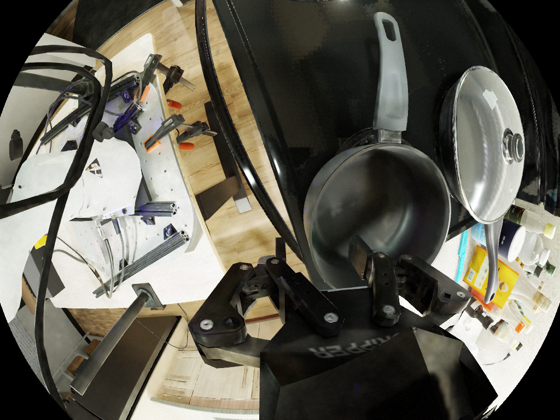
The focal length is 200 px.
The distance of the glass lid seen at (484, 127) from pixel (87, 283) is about 42.3 inches.
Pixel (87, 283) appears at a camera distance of 18.0 inches.
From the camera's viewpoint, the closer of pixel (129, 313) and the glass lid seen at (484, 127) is the glass lid seen at (484, 127).
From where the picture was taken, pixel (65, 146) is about 11.8 inches away.
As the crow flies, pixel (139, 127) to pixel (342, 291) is 18.0 inches.
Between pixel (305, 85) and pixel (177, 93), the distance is 46.5 inches.
